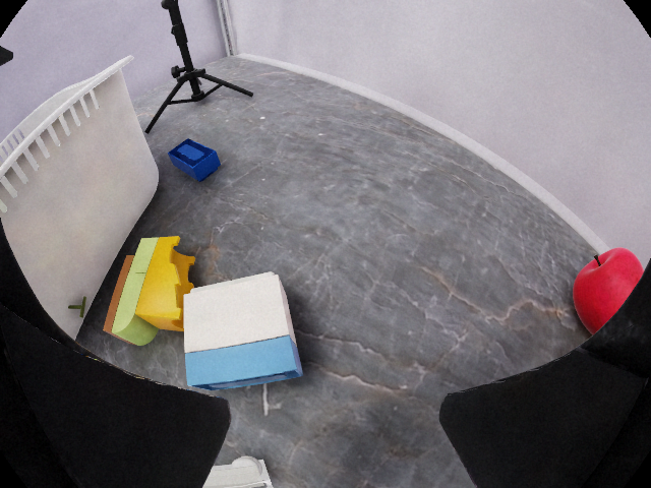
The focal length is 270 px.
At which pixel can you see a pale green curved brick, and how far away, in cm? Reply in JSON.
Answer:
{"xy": [133, 323], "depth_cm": 14.1}

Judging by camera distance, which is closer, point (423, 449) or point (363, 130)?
point (423, 449)

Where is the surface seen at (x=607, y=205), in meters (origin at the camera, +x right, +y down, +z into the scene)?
(0.332, -0.045, 0.182)

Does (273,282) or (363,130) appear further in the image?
(363,130)

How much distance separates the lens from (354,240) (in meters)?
0.209

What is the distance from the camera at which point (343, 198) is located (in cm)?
23.5

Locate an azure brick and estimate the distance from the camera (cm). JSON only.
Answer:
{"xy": [257, 365], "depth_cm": 12.6}

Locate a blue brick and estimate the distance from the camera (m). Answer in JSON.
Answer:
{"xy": [208, 160], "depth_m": 0.248}

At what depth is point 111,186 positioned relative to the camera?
17.3 centimetres

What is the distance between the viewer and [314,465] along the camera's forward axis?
118 millimetres

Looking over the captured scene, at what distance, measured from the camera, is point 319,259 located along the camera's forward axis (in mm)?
200

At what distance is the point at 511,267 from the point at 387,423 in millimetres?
160

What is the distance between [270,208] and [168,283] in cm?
11.1

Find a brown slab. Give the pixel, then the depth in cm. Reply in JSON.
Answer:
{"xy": [110, 324], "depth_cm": 13.6}

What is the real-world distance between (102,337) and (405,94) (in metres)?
0.481

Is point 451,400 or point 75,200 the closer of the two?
point 451,400

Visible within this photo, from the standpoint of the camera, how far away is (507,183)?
0.247m

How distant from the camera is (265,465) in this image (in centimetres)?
11.8

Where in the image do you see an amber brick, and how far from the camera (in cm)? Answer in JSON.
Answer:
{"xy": [167, 270], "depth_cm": 16.0}

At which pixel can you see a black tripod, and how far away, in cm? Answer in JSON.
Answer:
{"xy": [182, 41], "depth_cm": 28.6}

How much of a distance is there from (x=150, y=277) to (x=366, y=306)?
0.154 m

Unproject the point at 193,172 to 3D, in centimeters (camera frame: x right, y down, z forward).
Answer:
(-13.5, -7.4, 24.3)

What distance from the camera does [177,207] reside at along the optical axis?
0.240 m
